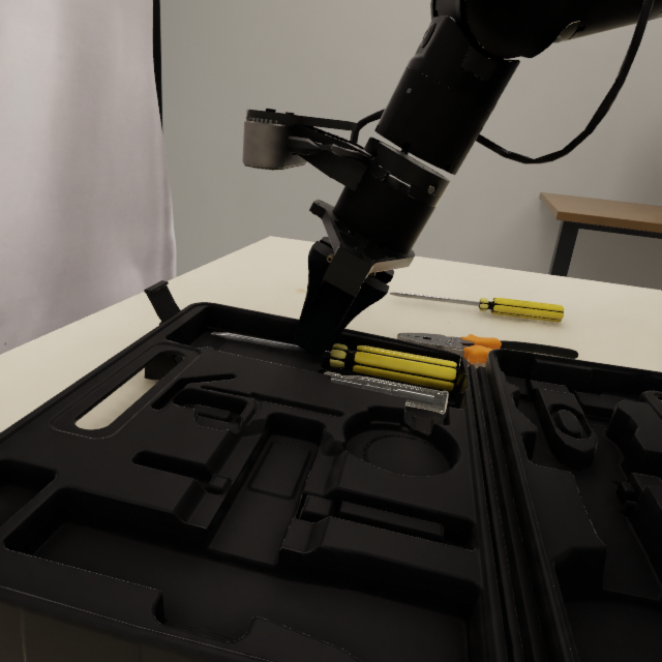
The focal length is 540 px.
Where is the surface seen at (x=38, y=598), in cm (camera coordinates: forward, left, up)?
(15.9, 8.6, -7.9)

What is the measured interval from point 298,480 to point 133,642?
107 mm

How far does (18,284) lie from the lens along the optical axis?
30.57 inches

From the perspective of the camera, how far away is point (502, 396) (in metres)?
0.311

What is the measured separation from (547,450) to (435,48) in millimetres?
231

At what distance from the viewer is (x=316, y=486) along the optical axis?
236 mm

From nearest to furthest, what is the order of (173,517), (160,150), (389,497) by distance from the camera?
(173,517)
(389,497)
(160,150)

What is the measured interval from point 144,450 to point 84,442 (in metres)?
0.026

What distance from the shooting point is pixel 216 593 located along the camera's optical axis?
0.623 ft

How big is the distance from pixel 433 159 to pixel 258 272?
0.360 meters

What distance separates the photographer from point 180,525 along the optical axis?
0.664 ft

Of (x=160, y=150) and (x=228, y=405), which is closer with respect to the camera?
(x=228, y=405)

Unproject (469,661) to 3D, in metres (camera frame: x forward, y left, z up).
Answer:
(0.178, -0.046, -0.110)

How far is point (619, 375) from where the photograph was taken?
37.0cm

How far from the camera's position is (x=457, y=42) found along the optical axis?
283 mm

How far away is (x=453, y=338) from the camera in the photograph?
0.454 metres

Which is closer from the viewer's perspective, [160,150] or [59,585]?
[59,585]
